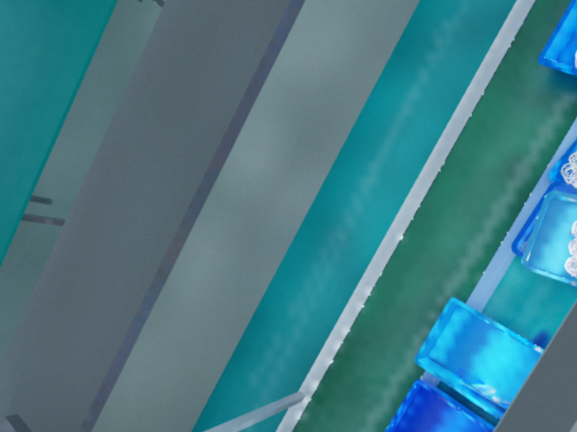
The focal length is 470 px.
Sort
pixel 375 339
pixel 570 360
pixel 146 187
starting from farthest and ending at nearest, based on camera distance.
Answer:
pixel 375 339, pixel 146 187, pixel 570 360

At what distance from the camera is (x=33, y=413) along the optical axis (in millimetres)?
1085

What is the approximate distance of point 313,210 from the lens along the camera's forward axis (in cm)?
200.5

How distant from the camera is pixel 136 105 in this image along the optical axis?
105.9cm

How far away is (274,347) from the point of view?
2.002 metres

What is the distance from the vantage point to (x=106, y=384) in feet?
3.322

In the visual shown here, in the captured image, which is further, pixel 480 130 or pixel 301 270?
pixel 301 270

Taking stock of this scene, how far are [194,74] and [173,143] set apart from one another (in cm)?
14.7

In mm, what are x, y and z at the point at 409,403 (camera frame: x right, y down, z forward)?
(441, 681, 1683)

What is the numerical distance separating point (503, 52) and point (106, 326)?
1601 mm

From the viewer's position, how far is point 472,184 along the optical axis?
5.631 feet

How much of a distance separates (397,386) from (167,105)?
1.311m

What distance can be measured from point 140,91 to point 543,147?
1.327 m

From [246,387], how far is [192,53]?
1501 millimetres

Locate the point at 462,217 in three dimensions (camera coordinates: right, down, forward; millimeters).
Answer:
(636, 6, 1716)

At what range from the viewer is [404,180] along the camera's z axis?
1836mm

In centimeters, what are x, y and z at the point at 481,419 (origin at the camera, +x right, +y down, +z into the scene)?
(65.7, 69.3, 156.3)

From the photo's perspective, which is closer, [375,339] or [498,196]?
[498,196]

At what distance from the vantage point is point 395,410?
5.677 ft

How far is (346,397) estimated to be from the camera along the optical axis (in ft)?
5.988

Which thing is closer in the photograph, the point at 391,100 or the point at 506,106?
the point at 506,106

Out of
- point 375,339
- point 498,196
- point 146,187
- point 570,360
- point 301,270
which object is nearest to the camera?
point 570,360

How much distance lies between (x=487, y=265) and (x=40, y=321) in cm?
139.2
